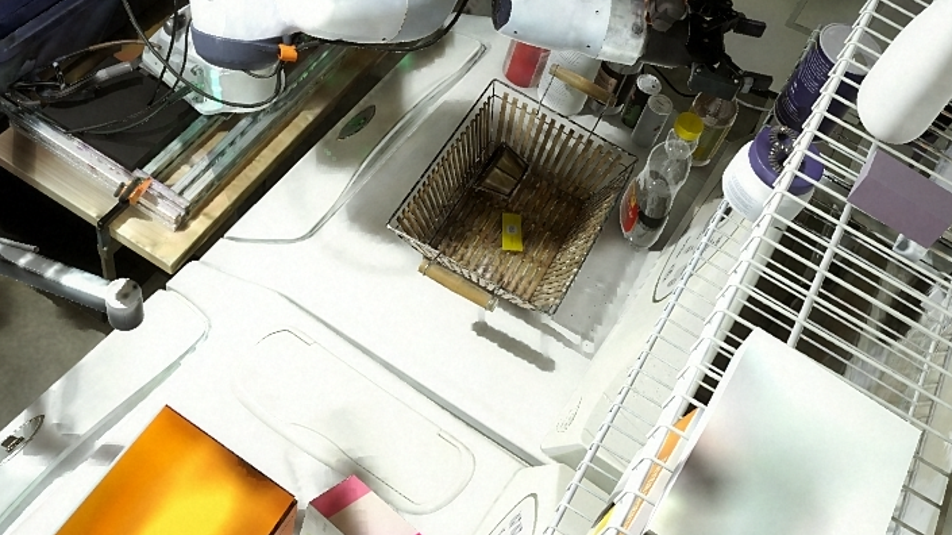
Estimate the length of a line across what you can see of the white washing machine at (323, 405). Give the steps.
Real size ~ 33.1 cm
Endpoints: (241, 348), (456, 497)
Size in the image = sqrt((456 - 241)**2 + (497 - 348)**2) = 262 px
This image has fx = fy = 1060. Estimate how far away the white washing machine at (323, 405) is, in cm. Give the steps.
Depth = focal length * real size / size in the image = 1060 * 33.1 / 262 = 133.9 cm
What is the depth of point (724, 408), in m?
0.63
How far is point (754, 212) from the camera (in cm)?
126.0
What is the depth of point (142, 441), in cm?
95.1
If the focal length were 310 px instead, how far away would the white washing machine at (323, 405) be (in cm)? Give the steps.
Depth = focal length * real size / size in the image = 310 * 33.1 / 262 = 39.2 cm
